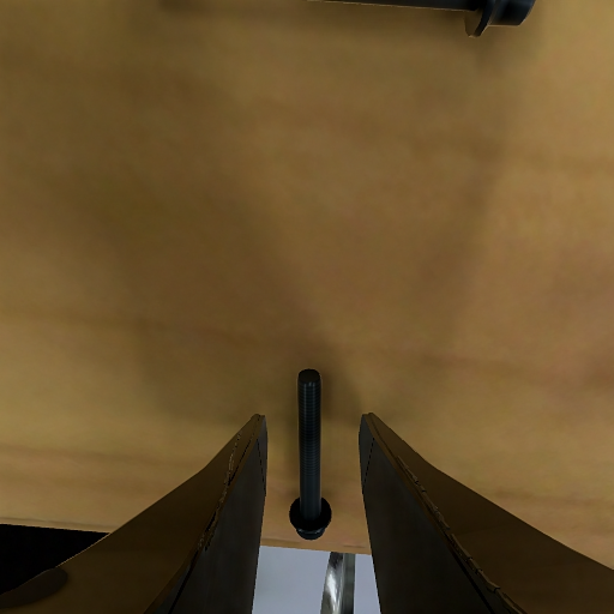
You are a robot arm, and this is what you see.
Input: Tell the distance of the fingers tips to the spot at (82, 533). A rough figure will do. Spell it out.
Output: Five inches
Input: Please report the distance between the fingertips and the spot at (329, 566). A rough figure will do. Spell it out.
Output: Nine inches
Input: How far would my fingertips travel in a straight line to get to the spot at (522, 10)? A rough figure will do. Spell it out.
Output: Three inches
